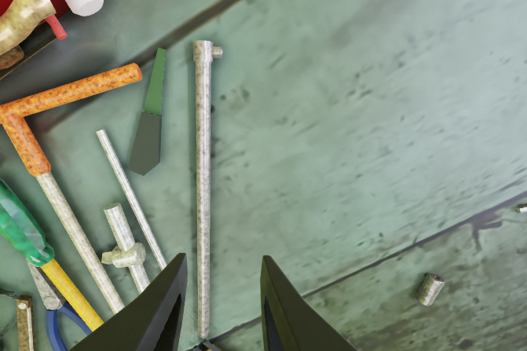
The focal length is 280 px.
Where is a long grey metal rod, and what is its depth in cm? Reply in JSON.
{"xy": [205, 58], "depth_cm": 18.5}
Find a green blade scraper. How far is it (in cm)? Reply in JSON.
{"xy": [146, 146], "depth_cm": 20.8}
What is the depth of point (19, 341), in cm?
26.8
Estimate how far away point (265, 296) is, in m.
0.099
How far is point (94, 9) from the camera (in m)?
0.172
